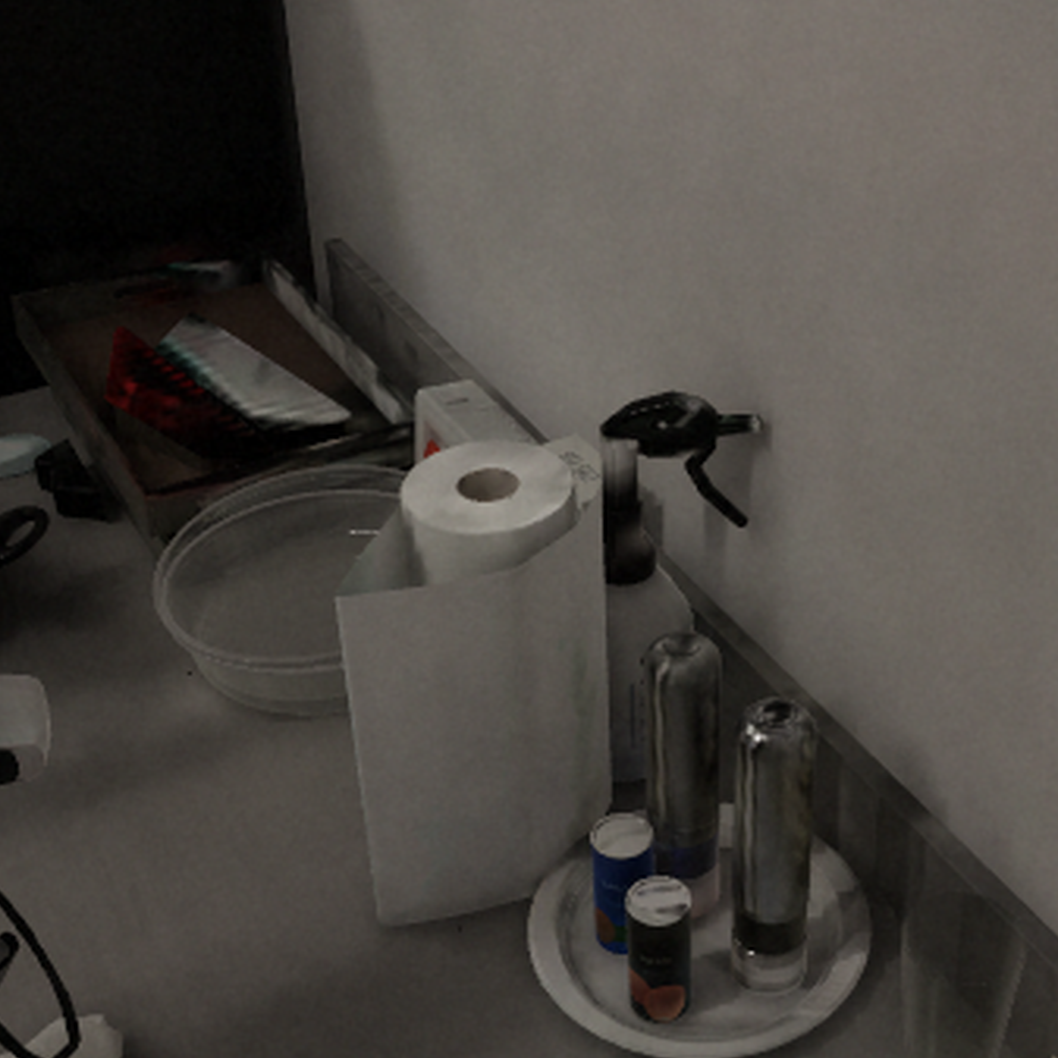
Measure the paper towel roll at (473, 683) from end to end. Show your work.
Actual size ≈ 32.0 cm
Edges: (465, 443), (481, 910)
Size in the image = √((481 - 465)² + (910 - 443)²) = 467 px
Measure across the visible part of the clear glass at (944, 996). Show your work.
Actual size ≈ 6.5 cm
Edges: (904, 996), (1014, 996)
Size in the image = 1014 - 904 = 110 px
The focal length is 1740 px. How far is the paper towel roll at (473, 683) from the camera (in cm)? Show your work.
Distance from the camera = focal length × actual size / size in the image = 1740 × 32.0 / 467 = 119.2 cm
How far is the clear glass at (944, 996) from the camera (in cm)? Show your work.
Distance from the camera = focal length × actual size / size in the image = 1740 × 6.5 / 110 = 102.8 cm
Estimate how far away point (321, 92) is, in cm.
181.2
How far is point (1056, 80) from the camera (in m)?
0.84
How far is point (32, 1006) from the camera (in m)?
1.12
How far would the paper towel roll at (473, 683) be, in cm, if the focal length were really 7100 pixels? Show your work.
Distance from the camera = focal length × actual size / size in the image = 7100 × 32.0 / 467 = 486.5 cm
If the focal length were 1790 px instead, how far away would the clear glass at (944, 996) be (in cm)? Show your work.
Distance from the camera = focal length × actual size / size in the image = 1790 × 6.5 / 110 = 105.8 cm
